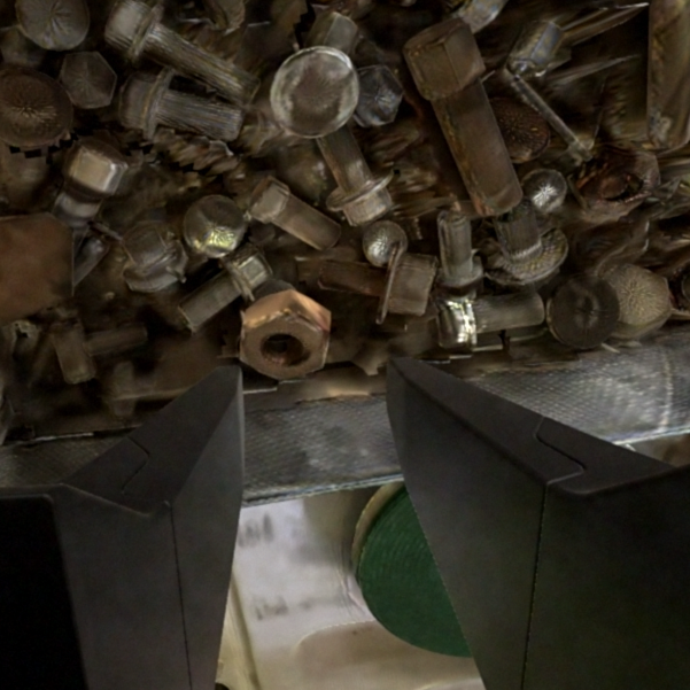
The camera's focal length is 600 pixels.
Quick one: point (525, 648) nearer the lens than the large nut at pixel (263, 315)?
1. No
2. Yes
2.
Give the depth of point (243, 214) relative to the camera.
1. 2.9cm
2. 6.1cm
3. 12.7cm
3.
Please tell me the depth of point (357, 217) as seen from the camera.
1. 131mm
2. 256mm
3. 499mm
1.
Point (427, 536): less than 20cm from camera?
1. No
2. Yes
2.
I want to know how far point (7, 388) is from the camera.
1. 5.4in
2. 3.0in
1.
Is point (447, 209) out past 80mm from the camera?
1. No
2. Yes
2.
